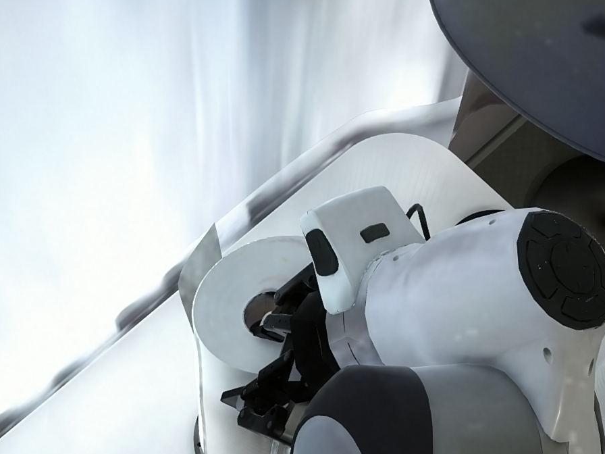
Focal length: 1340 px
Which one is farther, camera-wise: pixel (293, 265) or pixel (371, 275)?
Pixel (293, 265) is the more distant one.
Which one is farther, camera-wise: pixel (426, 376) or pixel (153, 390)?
Pixel (153, 390) is the more distant one.
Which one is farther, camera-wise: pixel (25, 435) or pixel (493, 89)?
Pixel (25, 435) is the more distant one.
